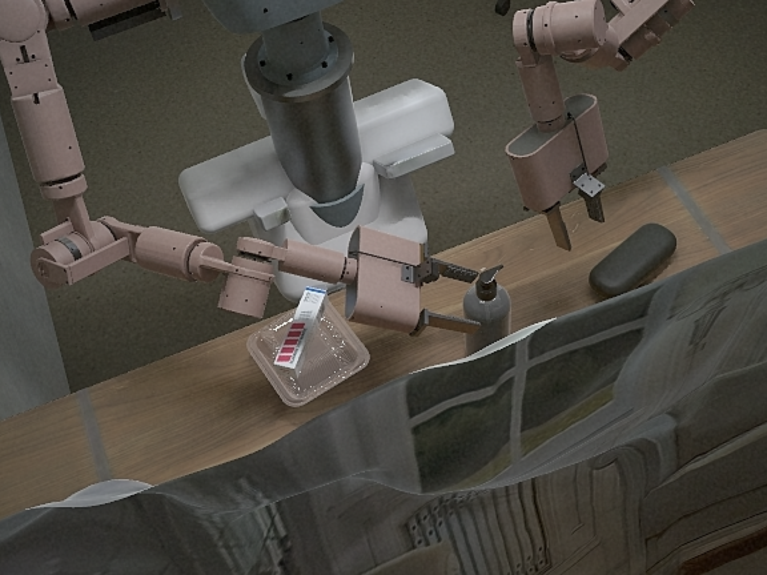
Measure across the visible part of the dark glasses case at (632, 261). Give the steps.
Real size ≈ 7.0 cm
Edge pixels: (618, 244), (647, 278)
Size in the image = √((647 − 618)² + (278 − 244)²) = 45 px
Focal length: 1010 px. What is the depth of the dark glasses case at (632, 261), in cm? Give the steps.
Distance from the camera = focal length × real size ÷ size in the image = 1010 × 7.0 ÷ 45 = 157.1 cm
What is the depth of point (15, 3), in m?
1.35
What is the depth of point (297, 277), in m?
1.94
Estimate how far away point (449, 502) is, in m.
0.86
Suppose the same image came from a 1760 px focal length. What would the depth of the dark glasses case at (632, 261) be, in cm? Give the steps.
Distance from the camera = focal length × real size ÷ size in the image = 1760 × 7.0 ÷ 45 = 273.8 cm
